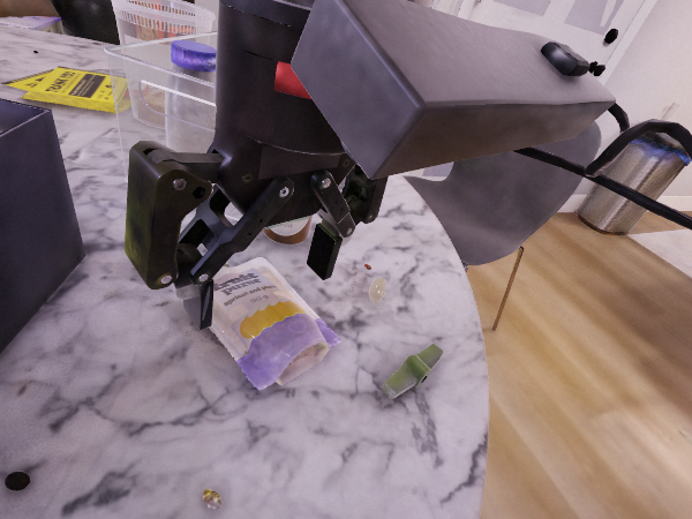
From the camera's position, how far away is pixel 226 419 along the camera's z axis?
22.5 centimetres

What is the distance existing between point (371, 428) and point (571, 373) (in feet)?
4.835

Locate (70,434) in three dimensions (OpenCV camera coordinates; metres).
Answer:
(-0.146, 0.092, 0.198)

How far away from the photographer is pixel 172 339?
0.257 m

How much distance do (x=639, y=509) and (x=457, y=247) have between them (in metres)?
0.883

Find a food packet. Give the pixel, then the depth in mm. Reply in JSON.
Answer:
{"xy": [290, 341], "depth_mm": 244}

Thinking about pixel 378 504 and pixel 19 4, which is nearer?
pixel 378 504

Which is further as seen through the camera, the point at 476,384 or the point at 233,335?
the point at 476,384

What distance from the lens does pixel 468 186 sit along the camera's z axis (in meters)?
1.354

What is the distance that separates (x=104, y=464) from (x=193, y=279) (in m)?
0.108

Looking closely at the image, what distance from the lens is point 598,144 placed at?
1030 millimetres

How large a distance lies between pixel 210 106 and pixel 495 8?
1.617 metres

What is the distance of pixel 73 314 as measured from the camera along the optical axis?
252 millimetres

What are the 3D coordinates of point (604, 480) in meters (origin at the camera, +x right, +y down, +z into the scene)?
(0.744, 0.635, 1.118)

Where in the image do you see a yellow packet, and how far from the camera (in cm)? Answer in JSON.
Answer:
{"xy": [50, 89], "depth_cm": 49.6}

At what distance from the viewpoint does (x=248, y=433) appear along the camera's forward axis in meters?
0.222

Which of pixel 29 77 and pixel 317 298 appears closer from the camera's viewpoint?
pixel 317 298

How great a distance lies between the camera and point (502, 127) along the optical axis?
10.0 cm

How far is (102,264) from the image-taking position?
29.2cm
